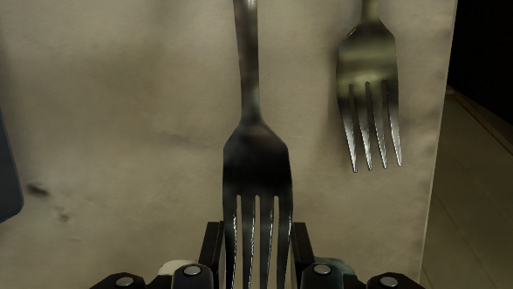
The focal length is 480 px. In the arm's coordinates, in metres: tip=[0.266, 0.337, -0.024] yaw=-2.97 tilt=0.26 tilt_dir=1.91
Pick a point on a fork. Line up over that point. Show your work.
Fork: at (366, 52)
Where the gripper would land: (252, 178)
Offset right in the image ~ 0.049 m
Offset up in the image ~ 0.064 m
Image right, in the arm's axes = (cos(yaw), sin(yaw)) = (cos(-2.97), sin(-2.97)) = (-0.985, -0.171)
Image up, in the arm's axes = (-sin(yaw), cos(yaw)) = (0.171, -0.985)
Move = offset right * image right + offset up * image up = 0.049 * (-0.985, -0.171) + 0.064 * (0.171, -0.985) = (-0.037, -0.071) m
Target = tip + move = (0.266, 0.337) + (-0.037, -0.071) = (0.229, 0.266) m
Length of the move = sqrt((-0.037)**2 + (-0.071)**2) = 0.080 m
Lined up to begin with (within 0.02 m)? 0.080 >= 0.02, so no
